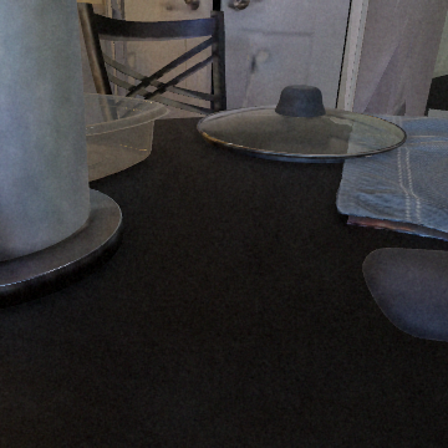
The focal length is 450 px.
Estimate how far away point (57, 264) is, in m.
0.26
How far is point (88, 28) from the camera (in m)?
1.06
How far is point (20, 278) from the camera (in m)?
0.25
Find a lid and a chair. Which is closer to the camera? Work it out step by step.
Lid: pixel (290, 123), depth: about 53.6 cm
Chair: pixel (133, 30), depth: about 122.4 cm
Comparison: 53.6 < 122.4
Closer: lid
